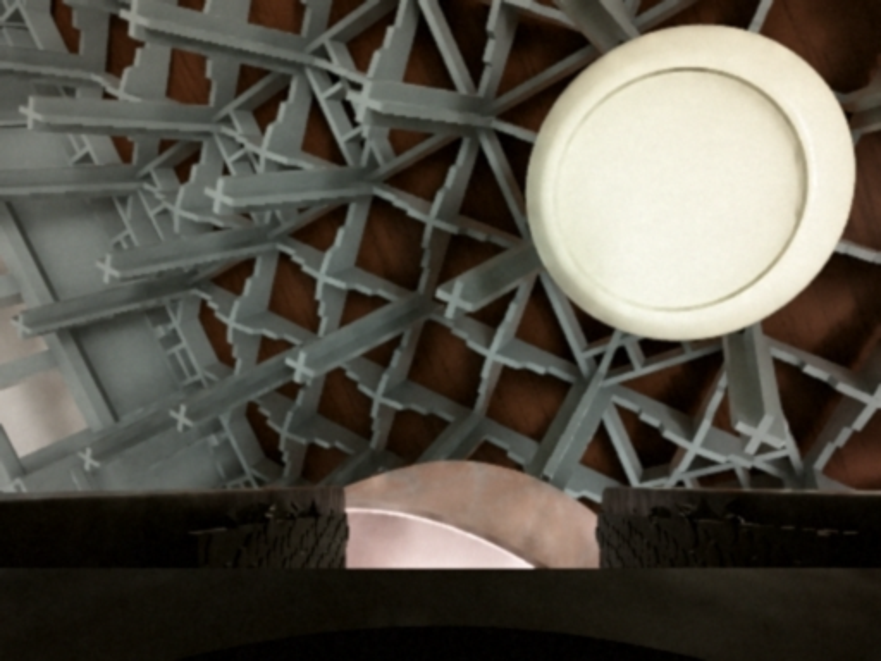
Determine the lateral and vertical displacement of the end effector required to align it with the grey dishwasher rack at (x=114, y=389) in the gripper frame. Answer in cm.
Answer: Left by 15.5 cm, then down by 2.4 cm
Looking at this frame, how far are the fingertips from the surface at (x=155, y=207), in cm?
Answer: 26.1 cm
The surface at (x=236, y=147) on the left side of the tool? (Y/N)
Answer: Y
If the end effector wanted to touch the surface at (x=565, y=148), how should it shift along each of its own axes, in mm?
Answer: Right by 19 mm, then up by 61 mm, then forward by 33 mm
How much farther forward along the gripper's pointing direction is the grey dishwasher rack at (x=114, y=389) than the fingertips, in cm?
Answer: 19.4 cm
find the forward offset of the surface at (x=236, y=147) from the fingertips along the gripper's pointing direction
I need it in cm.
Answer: 19.6 cm
